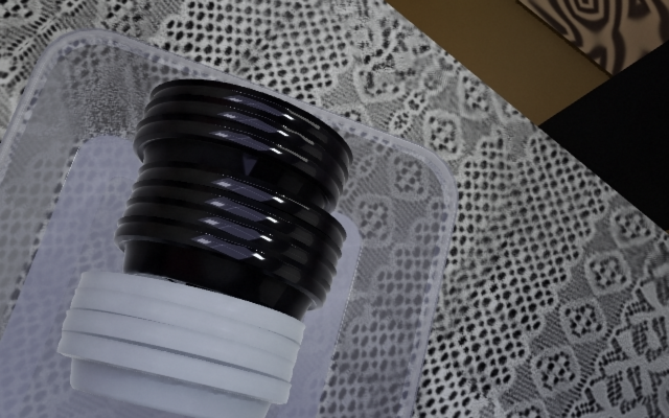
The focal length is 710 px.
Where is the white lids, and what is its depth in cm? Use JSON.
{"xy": [254, 355], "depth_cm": 22.8}
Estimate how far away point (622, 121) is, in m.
0.649
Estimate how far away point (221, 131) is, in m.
0.238
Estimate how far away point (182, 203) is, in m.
0.234
